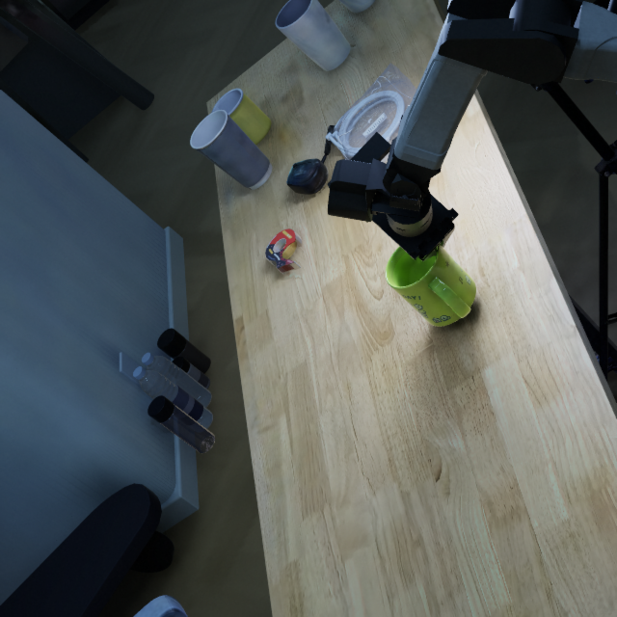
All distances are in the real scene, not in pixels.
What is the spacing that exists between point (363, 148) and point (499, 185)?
325mm

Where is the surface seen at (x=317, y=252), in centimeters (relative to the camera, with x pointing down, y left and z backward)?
(-8.9, -1.4, -214.2)

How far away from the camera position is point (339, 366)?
1934 mm

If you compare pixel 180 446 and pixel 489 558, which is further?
pixel 180 446

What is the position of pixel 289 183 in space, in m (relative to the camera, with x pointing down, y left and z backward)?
(-0.208, 0.031, -2.260)

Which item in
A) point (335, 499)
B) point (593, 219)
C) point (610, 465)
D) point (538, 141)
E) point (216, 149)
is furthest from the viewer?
point (538, 141)

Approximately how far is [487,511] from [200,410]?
1776 mm

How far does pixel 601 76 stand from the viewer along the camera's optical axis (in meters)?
1.365

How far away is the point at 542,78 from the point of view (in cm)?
135.8

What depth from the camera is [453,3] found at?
1.386 metres

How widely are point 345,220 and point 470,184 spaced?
244 millimetres

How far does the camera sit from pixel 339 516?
5.748 ft

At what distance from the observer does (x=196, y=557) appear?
3.070 m

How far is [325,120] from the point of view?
2.365 m

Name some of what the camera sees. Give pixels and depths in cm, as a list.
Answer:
- tall grey cup (247, 161): 233.9 cm
- white cup (316, 33): 239.0 cm
- green mug (456, 295): 173.0 cm

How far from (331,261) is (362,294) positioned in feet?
0.403

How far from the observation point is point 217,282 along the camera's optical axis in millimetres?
3706

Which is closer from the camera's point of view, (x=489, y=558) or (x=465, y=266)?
(x=489, y=558)
